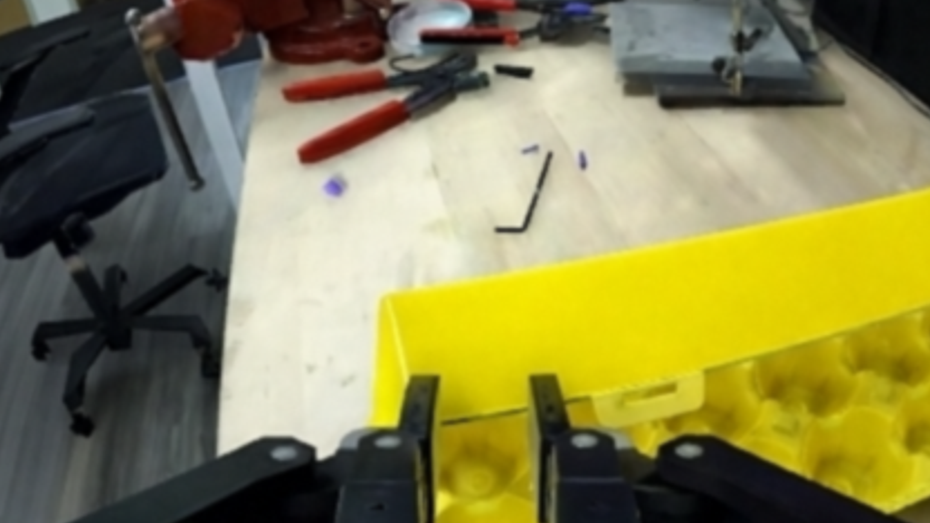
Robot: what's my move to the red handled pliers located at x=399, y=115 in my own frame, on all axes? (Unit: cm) 6.1 cm to the left, then 8.3 cm up, then 34.0 cm forward
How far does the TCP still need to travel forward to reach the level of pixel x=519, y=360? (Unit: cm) 1.1 cm
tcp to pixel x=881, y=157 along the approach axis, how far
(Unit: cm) 25.6 cm
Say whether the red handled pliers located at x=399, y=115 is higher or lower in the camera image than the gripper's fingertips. Higher
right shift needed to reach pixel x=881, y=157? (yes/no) Yes
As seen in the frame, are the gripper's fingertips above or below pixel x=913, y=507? Above
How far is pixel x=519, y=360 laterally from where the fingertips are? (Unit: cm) 0.9 cm to the right
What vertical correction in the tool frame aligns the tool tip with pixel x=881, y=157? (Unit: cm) 5.7 cm up
